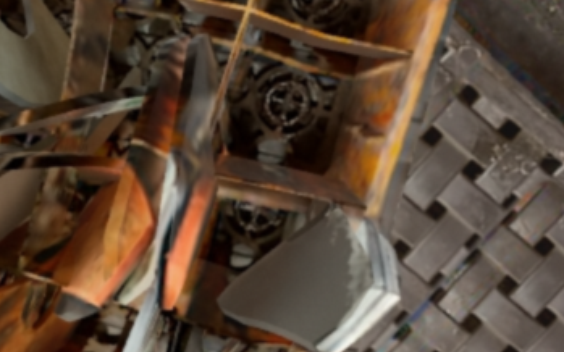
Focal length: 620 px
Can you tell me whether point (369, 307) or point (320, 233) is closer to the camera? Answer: point (369, 307)
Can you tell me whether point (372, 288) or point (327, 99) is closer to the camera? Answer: point (372, 288)
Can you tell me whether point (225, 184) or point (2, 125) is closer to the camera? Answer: point (2, 125)
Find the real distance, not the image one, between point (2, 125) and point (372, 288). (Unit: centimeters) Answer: 12.9 cm
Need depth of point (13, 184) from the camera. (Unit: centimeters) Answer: 24.0 cm
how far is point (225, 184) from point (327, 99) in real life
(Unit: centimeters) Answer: 8.0 cm
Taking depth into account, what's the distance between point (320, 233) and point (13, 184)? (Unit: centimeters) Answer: 12.8 cm
